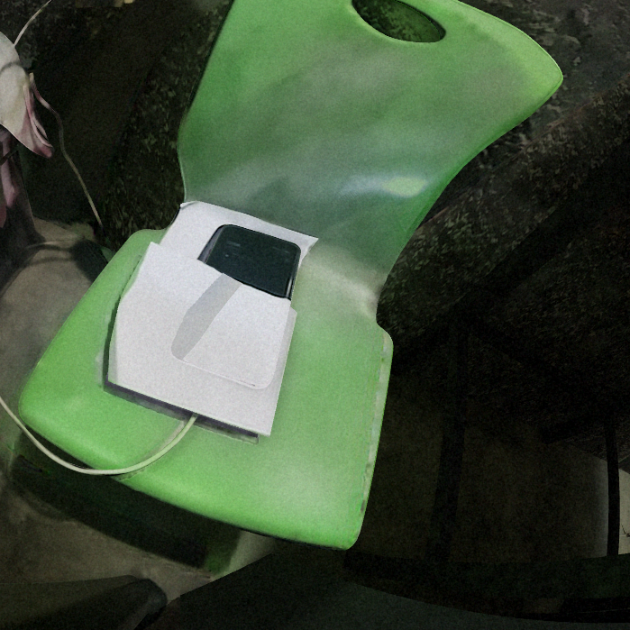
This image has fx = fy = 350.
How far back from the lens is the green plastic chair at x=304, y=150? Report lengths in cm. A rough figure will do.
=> Roughly 32 cm.
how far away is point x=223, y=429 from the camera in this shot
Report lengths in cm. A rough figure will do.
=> Roughly 24 cm.
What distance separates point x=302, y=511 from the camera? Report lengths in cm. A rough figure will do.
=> Roughly 22 cm.
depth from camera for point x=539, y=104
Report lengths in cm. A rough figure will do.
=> Roughly 22 cm.
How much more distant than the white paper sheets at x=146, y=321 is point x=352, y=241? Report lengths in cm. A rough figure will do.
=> Roughly 12 cm.
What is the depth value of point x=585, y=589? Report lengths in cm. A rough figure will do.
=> Roughly 13 cm.
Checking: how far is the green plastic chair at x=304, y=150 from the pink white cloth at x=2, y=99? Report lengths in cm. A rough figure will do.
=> Roughly 33 cm.
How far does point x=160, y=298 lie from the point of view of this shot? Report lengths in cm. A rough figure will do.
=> Roughly 25 cm.
